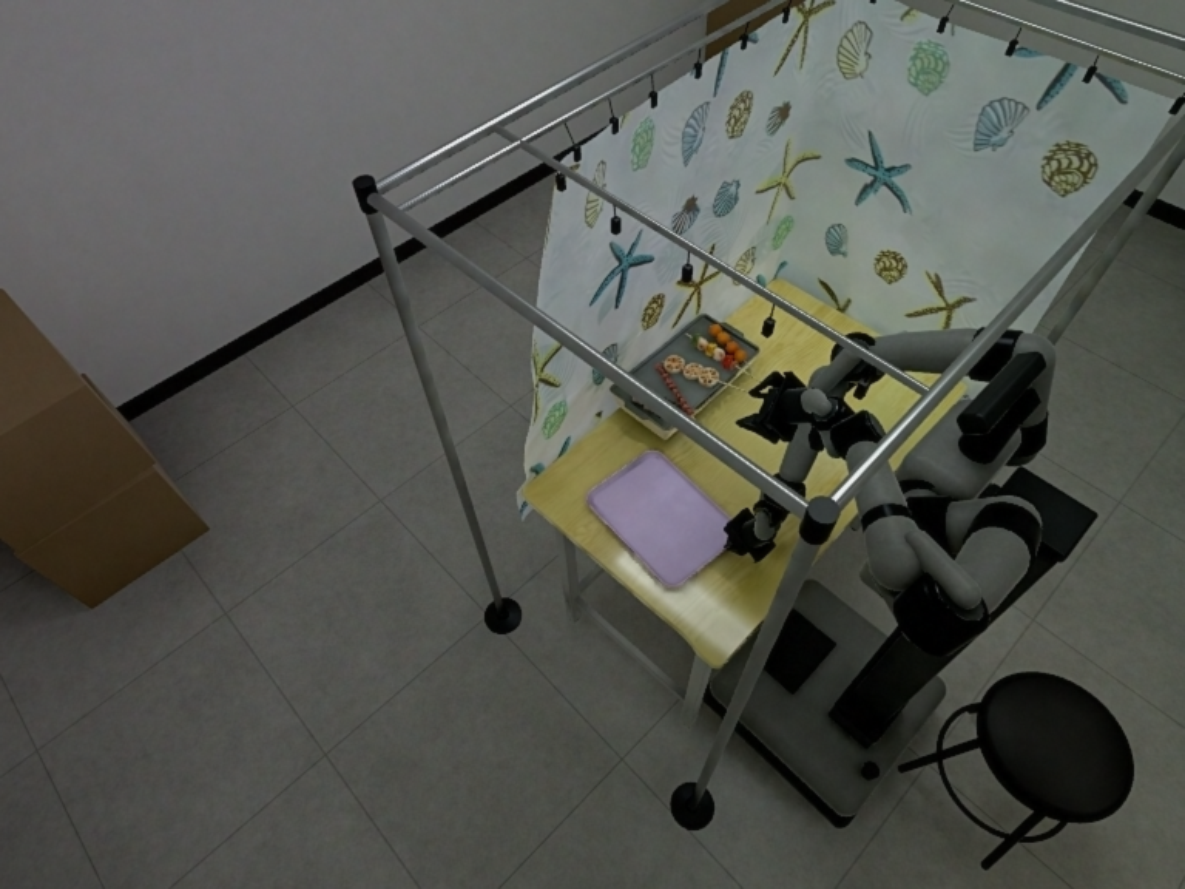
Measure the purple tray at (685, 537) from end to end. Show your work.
Physical size ≈ 31.0 cm
Edge pixels: (619, 469), (707, 563)
Apparent size = √((707 − 619)² + (563 − 469)²) = 129 px
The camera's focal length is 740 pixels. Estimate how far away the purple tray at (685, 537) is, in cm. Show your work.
Distance from the camera = focal length × physical size ÷ apparent size = 740 × 31.0 ÷ 129 = 177.8 cm
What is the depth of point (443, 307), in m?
3.17
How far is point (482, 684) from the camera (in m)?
2.22
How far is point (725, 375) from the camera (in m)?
1.85
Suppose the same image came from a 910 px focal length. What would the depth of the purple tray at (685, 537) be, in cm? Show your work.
Distance from the camera = focal length × physical size ÷ apparent size = 910 × 31.0 ÷ 129 = 218.7 cm
